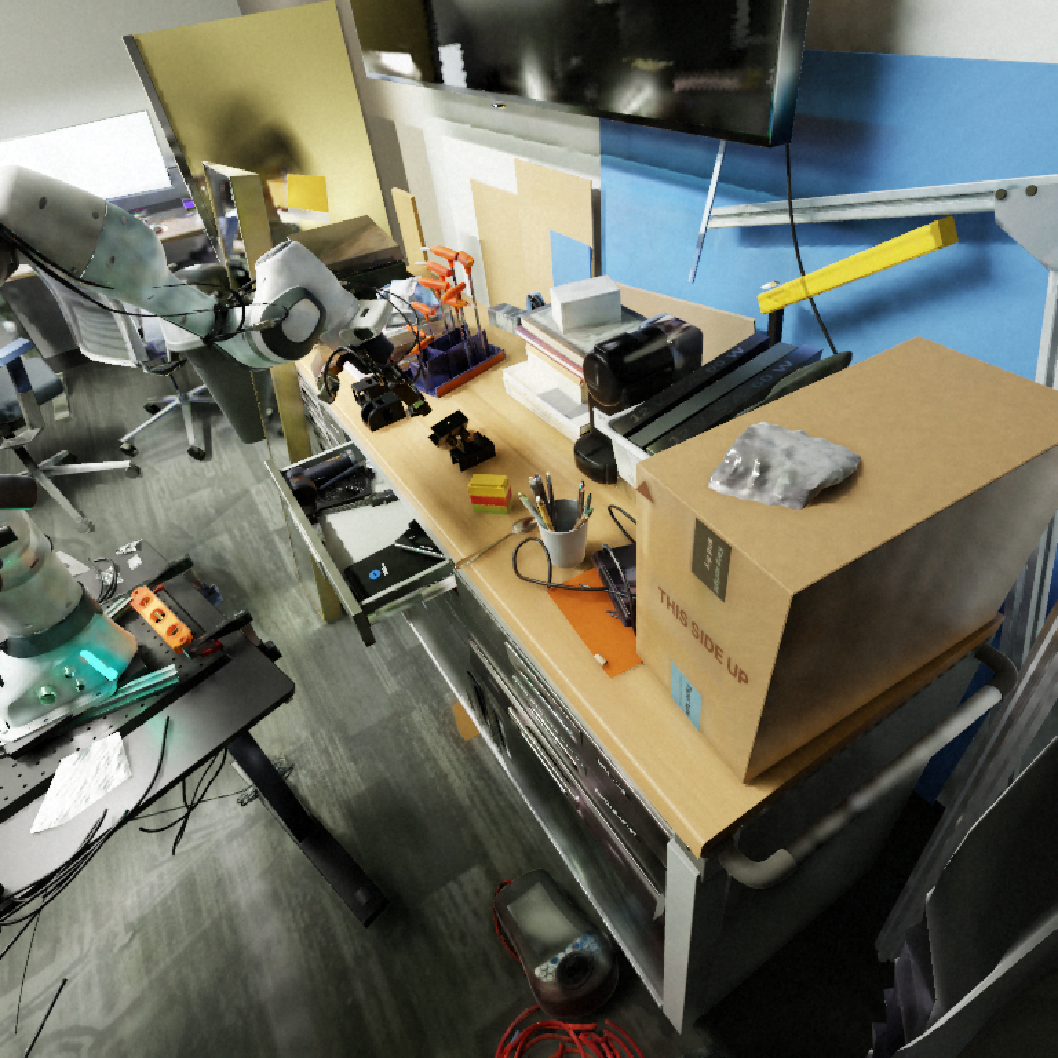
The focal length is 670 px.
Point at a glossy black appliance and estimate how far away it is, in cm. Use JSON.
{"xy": [613, 389], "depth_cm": 106.0}
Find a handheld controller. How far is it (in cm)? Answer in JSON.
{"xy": [565, 963], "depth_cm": 134.4}
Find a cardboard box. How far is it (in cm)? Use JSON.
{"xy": [875, 551], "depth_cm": 56.7}
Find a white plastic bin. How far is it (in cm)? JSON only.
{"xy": [623, 445], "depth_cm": 101.2}
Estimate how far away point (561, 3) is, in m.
1.265
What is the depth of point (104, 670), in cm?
104.9
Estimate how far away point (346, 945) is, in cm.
153.5
